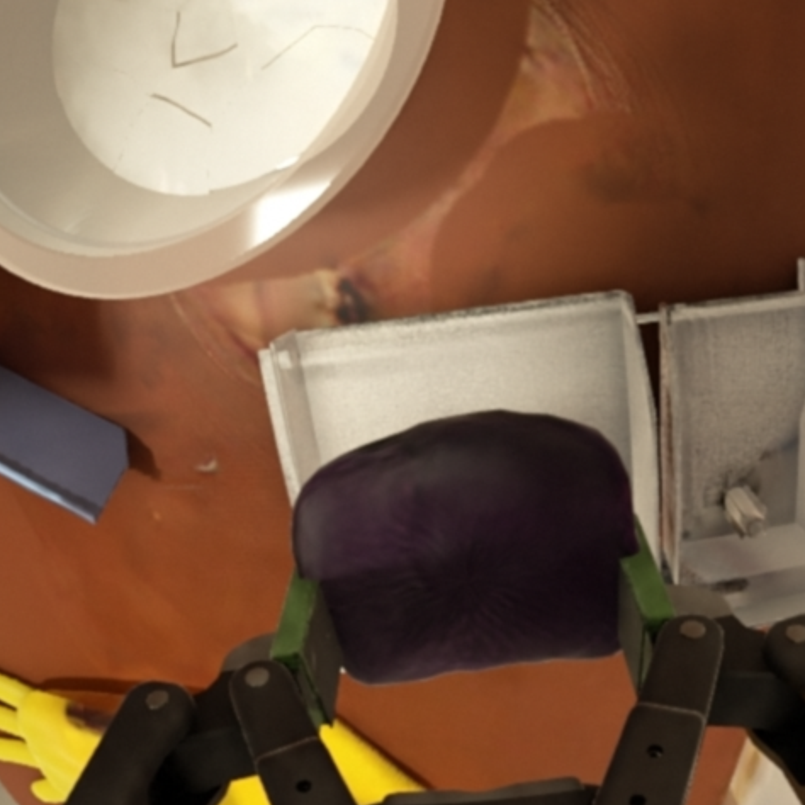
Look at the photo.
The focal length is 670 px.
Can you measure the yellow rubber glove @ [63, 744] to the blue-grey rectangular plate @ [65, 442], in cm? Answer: roughly 18.7 cm
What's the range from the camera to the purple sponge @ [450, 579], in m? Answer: roughly 0.142 m
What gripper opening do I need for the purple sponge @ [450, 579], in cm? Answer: roughly 7.2 cm
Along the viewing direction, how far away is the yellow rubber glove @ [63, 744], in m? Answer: roughly 0.269 m
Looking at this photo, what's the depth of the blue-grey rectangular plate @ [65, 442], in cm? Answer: roughly 21.8 cm
